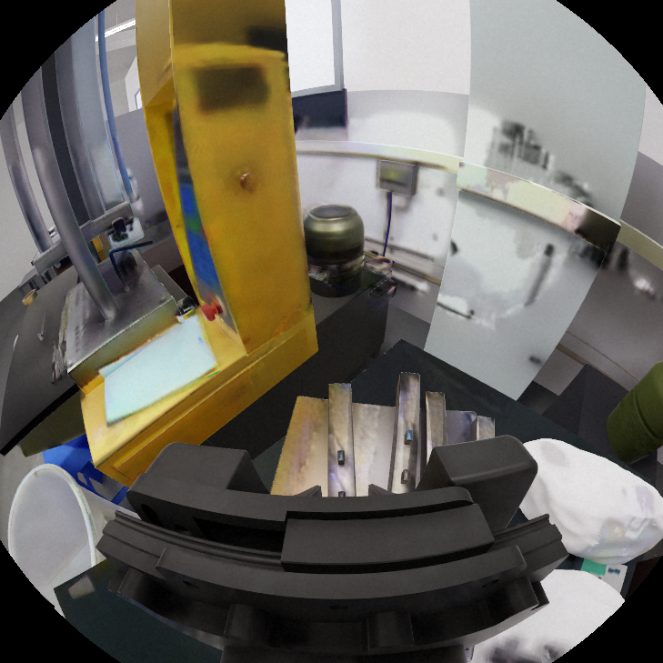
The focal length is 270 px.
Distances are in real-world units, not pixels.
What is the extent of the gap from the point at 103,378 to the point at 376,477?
55.4cm

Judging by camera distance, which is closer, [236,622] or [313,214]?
[236,622]

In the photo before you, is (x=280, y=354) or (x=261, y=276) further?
(x=280, y=354)

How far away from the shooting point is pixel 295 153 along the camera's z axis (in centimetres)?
32.9

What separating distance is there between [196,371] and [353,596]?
1.552 feet

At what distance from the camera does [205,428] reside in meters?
0.45

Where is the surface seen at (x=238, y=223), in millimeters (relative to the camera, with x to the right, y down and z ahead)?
(-122, -142, 325)

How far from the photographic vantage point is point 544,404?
1196 millimetres

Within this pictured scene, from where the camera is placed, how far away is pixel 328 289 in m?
1.01

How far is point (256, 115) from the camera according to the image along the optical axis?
25.7 centimetres

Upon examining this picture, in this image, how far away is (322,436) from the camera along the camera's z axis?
19.7 centimetres

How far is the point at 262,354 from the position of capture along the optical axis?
495 mm

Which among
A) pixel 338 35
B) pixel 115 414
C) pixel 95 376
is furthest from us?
pixel 338 35

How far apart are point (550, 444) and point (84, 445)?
125.4 centimetres

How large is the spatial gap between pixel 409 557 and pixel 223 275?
371 mm

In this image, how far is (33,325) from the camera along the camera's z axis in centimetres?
51.9

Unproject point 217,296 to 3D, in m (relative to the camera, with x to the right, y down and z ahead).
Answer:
(-0.189, -0.059, 0.425)
